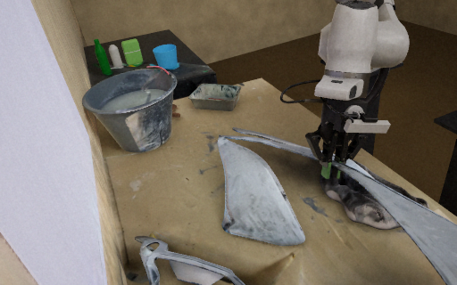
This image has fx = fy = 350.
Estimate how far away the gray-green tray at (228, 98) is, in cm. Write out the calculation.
Physical size ≈ 19.2 cm
Edges: (189, 95), (239, 98)
Apparent size = √((239 - 189)² + (98 - 95)²) = 50 px
Distance = focal length × physical size / apparent size = 350 × 19.2 / 50 = 134.4 cm
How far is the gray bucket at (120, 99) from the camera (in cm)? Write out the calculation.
Physical size ≈ 28.2 cm
Edges: (109, 132), (173, 74)
Apparent size = √((173 - 109)² + (132 - 74)²) = 86 px
Distance = focal length × physical size / apparent size = 350 × 28.2 / 86 = 114.8 cm
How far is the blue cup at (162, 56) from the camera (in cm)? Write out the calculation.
Physical size ≈ 11.1 cm
Edges: (155, 57), (176, 55)
Apparent size = √((176 - 155)² + (57 - 55)²) = 21 px
Distance = focal length × physical size / apparent size = 350 × 11.1 / 21 = 185.0 cm
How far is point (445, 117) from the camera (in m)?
1.10
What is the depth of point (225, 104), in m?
1.30
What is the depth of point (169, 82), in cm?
120.3
